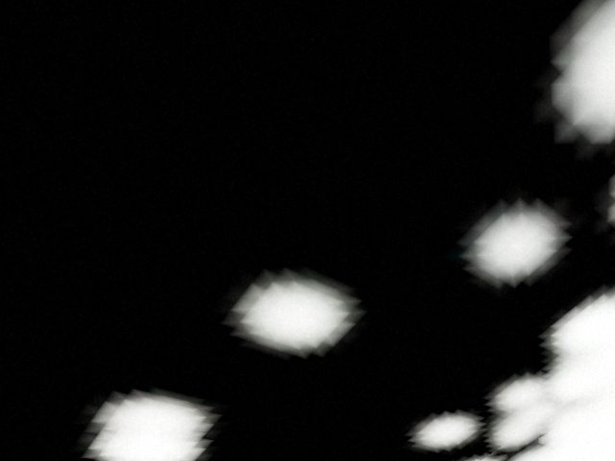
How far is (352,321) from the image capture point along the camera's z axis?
0.830 metres

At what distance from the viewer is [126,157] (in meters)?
0.567

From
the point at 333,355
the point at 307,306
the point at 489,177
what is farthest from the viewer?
the point at 333,355

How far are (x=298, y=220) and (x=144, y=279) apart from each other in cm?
25.0

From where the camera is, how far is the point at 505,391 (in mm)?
1086

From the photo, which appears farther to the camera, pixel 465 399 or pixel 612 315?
pixel 465 399

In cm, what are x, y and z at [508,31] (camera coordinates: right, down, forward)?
(25.2, -25.0, 56.4)

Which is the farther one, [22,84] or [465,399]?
[465,399]

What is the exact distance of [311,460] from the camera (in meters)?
1.104

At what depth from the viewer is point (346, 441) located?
1.081 meters

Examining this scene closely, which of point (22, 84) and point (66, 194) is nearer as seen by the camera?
point (22, 84)

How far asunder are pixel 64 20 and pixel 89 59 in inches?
1.65

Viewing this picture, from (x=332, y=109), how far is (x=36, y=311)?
533 mm

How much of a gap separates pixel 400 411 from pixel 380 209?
0.587m

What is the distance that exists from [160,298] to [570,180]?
2.243 feet

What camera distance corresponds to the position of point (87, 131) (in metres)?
0.538

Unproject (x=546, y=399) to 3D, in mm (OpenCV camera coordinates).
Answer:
(608, 430, 1147)

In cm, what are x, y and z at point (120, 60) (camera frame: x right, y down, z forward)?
(-20.7, -18.9, 50.0)

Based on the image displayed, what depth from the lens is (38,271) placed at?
640 millimetres

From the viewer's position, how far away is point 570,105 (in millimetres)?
645

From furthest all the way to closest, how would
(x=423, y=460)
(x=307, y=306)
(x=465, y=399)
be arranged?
(x=423, y=460), (x=465, y=399), (x=307, y=306)

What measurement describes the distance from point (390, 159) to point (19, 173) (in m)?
0.481

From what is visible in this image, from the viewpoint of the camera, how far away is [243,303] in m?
0.753
